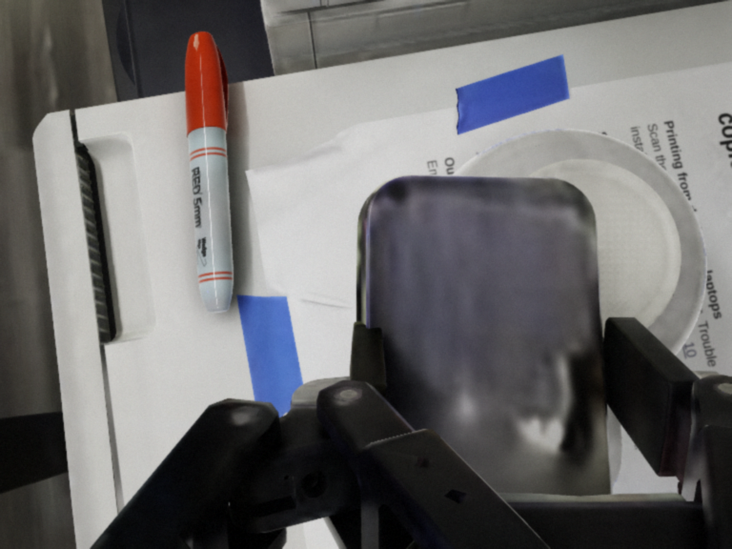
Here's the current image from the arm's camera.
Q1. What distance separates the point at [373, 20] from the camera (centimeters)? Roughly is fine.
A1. Maybe 34 cm.

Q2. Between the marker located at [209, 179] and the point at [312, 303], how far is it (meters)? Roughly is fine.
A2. Around 0.08 m.

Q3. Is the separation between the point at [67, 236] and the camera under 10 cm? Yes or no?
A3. No.

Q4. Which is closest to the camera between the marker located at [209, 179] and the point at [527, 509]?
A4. It's the point at [527, 509].

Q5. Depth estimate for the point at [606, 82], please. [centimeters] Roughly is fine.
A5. Somewhere near 34 cm.

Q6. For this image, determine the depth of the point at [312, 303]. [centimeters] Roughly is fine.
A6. Roughly 32 cm from the viewpoint.

